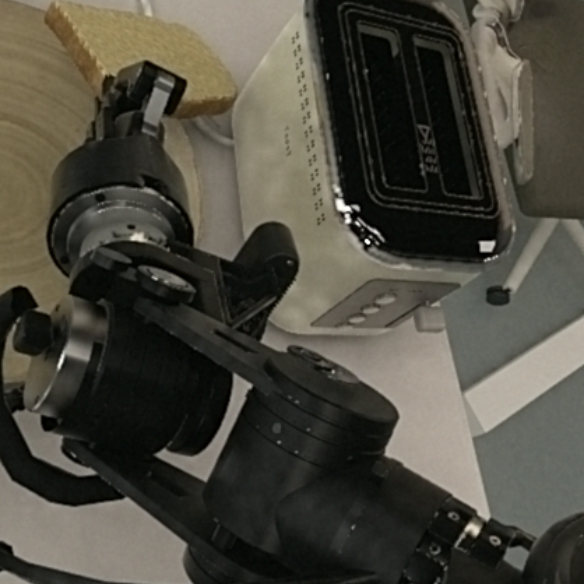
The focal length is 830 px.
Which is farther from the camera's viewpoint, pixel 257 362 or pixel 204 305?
pixel 204 305

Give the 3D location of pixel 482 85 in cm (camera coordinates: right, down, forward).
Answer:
(15.2, -16.5, 64.4)

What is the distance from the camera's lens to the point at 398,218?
1.817 ft

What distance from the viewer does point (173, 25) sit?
0.696 m

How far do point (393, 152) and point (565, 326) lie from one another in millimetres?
1366

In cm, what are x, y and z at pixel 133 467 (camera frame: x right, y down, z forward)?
(-6.7, 7.5, 37.0)

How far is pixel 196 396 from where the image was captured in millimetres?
380

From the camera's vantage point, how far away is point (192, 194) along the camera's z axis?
0.673 m

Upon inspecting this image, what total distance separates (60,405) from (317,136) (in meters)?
0.300

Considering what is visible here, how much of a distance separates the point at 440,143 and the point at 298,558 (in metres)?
0.411

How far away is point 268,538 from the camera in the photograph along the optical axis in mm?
321

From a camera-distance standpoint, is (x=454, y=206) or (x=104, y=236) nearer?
(x=104, y=236)

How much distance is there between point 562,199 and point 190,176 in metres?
0.826

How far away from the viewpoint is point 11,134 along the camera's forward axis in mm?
647

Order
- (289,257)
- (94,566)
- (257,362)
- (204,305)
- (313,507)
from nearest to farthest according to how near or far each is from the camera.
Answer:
(313,507), (257,362), (204,305), (289,257), (94,566)

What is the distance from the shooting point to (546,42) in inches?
56.91

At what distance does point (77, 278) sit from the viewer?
0.409 m
